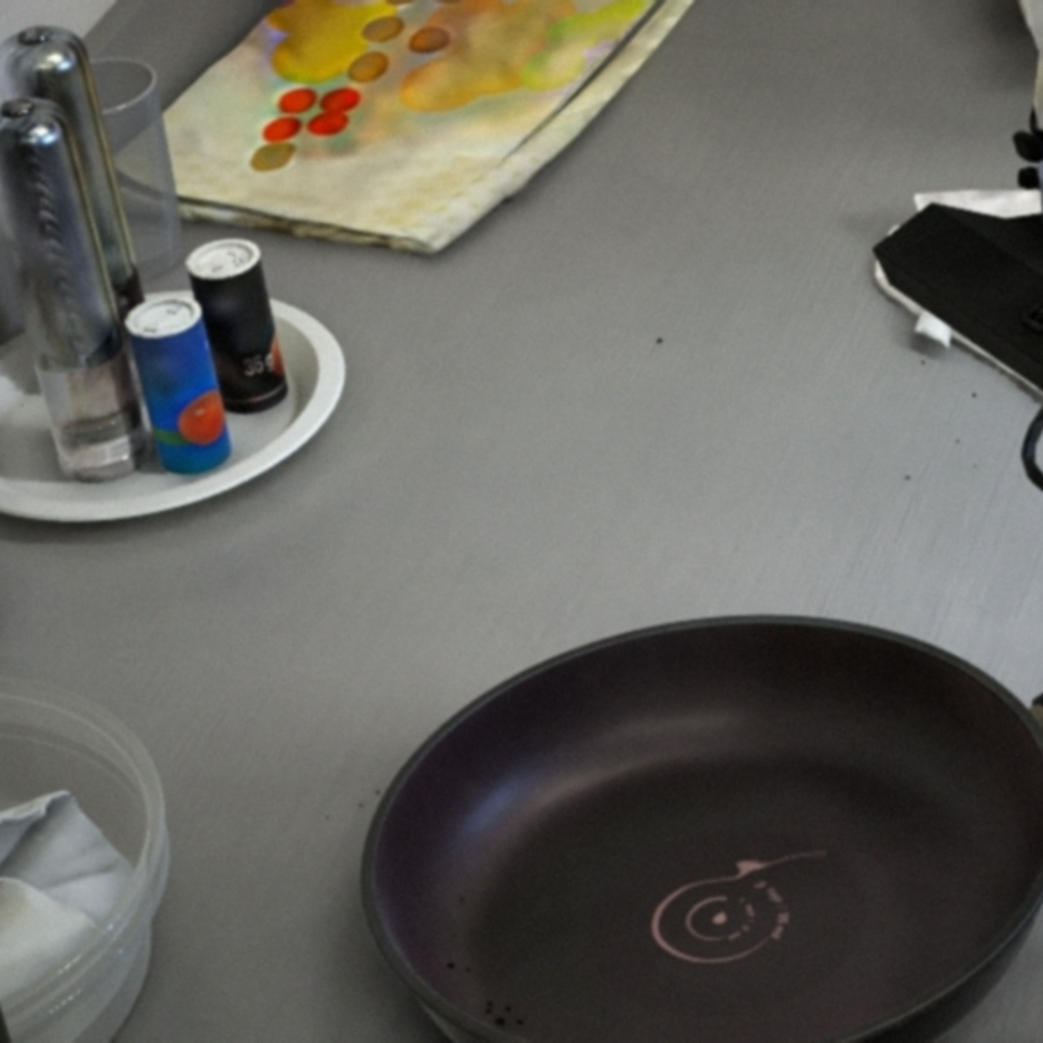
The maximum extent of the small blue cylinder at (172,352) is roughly 0.1 m.
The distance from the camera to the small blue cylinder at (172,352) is 1.9 m.
